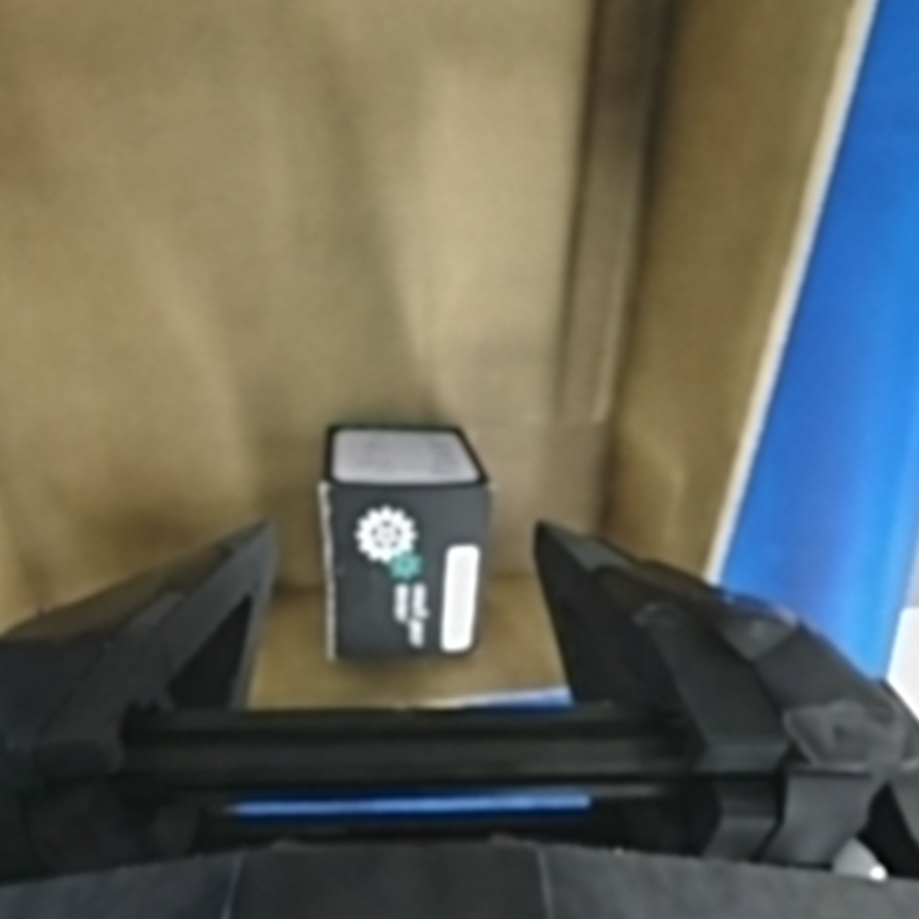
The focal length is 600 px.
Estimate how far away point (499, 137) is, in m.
0.171
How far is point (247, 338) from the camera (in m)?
0.187
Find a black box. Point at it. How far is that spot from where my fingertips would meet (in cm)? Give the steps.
Where the fingertips would meet: at (403, 528), depth ≈ 16.4 cm
Black box: at (405, 604), depth ≈ 17.6 cm
Ahead = object depth - fingertip depth = 17.6 - 16.4 = 1.2 cm
Right of the fingertips ≈ -0.1 cm
Down from the fingertips ≈ 2.2 cm
Straight-line distance = sqrt(ahead^2 + right^2 + down^2) = sqrt(1.2^2 + (-0.1)^2 + 2.2^2) = 2.5 cm
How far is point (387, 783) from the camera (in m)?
0.088
